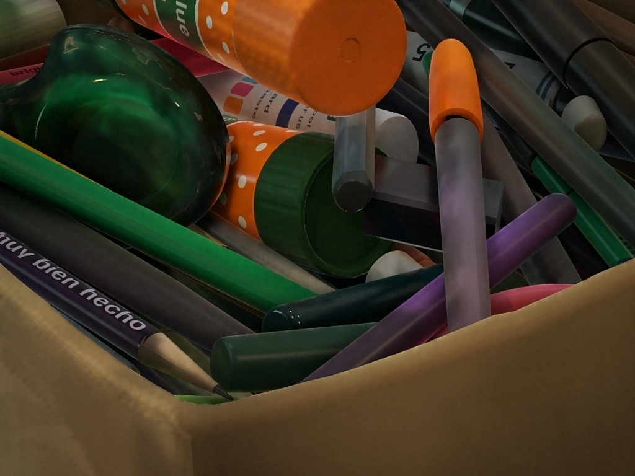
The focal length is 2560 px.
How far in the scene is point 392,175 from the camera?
49.3cm

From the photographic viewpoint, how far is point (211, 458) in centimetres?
36.1

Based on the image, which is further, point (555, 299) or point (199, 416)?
point (555, 299)

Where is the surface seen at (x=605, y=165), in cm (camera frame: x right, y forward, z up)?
(5.7, 50.3, 1.4)

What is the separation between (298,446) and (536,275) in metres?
0.129

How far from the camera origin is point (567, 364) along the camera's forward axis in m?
0.395

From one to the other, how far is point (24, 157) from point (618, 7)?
0.145 metres

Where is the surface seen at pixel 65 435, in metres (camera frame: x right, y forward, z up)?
(-0.038, 0.390, -0.030)

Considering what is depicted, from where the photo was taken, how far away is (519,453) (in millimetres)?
396

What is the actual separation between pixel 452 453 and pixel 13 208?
0.142m

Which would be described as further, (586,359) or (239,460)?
(586,359)

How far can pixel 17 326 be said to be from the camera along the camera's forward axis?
0.392 metres

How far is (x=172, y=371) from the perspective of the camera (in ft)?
1.483

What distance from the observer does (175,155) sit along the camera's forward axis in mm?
519

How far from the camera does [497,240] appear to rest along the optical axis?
1.544 ft

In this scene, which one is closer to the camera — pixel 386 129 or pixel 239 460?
pixel 239 460

